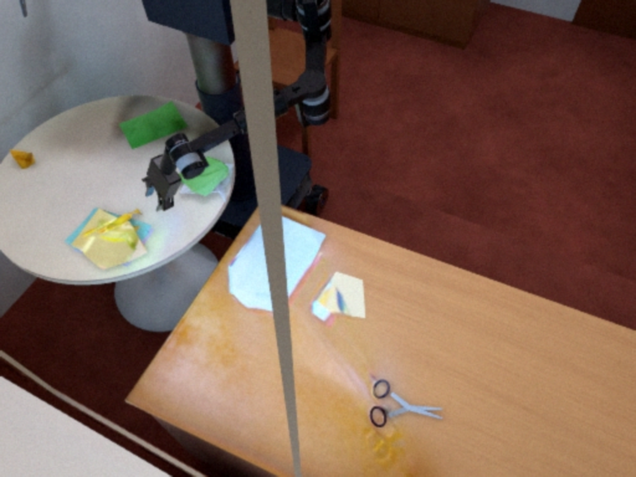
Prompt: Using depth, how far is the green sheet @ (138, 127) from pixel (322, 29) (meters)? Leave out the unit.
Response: 0.8

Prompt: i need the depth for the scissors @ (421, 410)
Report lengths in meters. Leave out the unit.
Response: 1.3

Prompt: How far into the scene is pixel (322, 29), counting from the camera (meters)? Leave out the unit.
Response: 1.4

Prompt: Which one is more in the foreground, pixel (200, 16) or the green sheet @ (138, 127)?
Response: pixel (200, 16)

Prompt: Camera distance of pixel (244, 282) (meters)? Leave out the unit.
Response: 1.5

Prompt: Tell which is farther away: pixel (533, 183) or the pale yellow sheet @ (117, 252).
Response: pixel (533, 183)

